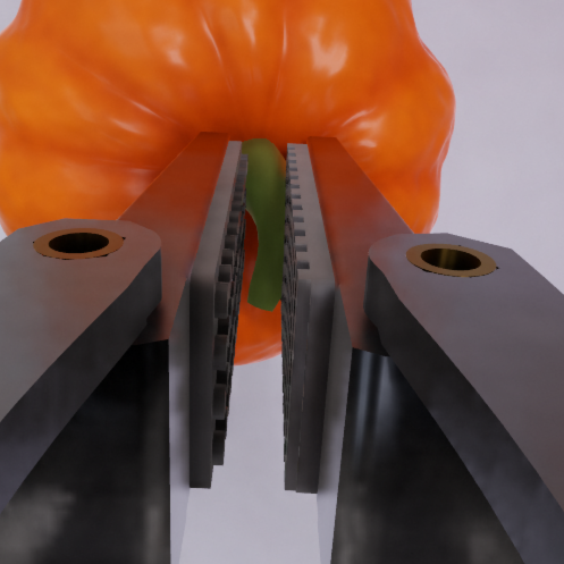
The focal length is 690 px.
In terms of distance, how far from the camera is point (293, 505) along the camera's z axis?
14.25 inches

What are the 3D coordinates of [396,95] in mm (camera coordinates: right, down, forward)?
(18, -29, 109)

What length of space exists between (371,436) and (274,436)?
316 mm

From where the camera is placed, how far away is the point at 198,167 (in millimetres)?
85

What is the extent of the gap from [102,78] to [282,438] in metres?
0.275

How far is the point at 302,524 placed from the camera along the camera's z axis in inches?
14.32

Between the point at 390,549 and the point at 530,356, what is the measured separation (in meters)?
0.022

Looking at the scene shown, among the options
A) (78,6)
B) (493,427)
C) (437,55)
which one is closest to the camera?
(493,427)

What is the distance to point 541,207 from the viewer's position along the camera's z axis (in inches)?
12.64

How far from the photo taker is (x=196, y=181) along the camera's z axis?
79mm

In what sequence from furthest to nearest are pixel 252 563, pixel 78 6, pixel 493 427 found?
pixel 252 563, pixel 78 6, pixel 493 427

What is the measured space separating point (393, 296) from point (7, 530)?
0.106 ft

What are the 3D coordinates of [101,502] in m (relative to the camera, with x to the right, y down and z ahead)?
(-0.013, 0.015, 0.048)

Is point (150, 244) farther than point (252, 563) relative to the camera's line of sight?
No

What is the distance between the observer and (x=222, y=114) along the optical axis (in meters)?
0.108

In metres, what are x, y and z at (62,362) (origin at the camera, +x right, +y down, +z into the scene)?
(-0.011, 0.004, 0.033)

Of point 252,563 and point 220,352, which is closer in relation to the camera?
point 220,352

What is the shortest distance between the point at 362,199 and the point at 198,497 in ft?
1.045

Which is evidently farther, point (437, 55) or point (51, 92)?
point (437, 55)

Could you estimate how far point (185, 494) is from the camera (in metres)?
0.061

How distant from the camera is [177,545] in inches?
2.22

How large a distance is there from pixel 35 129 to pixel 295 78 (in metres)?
0.042

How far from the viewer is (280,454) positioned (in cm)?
35.7
